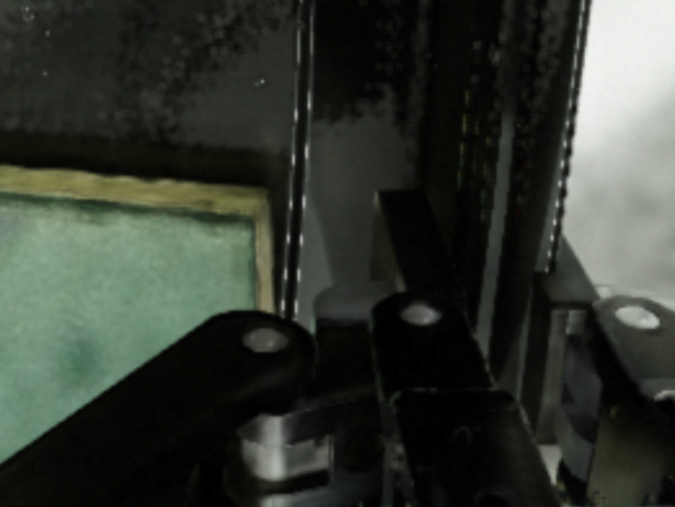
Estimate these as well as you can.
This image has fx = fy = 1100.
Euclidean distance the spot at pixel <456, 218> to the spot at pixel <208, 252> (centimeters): 5
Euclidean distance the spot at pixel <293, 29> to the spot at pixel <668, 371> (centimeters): 9
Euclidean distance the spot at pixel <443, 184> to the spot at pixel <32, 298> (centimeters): 8
